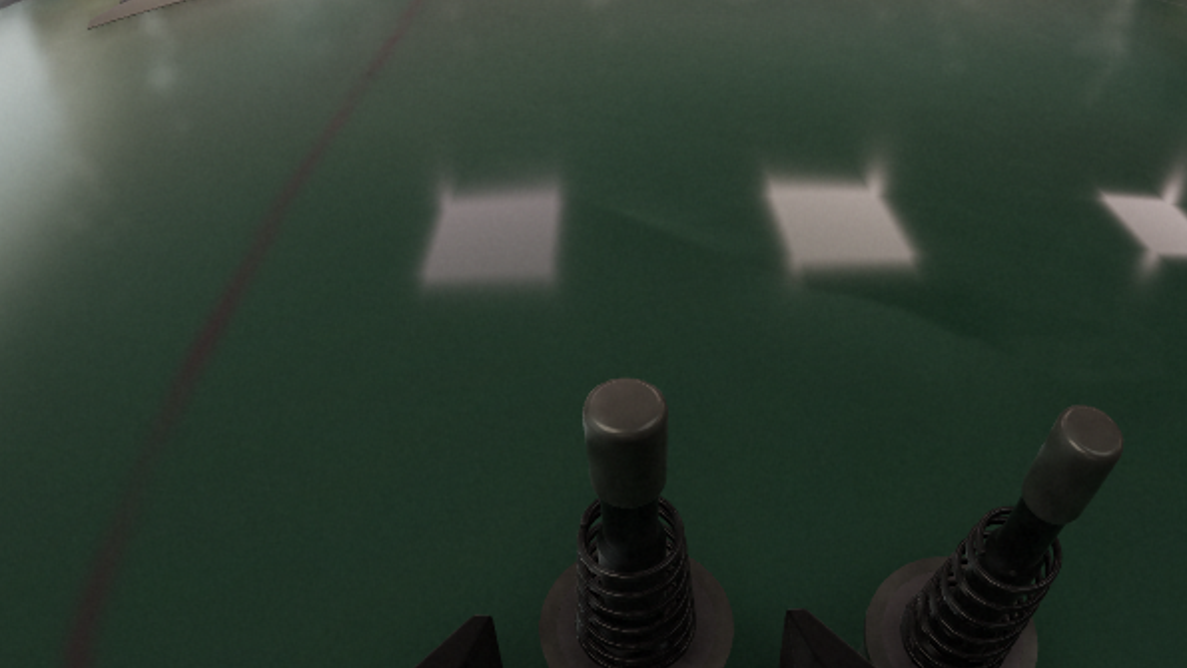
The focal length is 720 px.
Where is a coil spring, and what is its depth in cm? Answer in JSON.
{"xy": [679, 549], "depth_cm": 8.6}
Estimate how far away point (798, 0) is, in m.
0.497
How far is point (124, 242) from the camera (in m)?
0.247
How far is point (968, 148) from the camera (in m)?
0.311
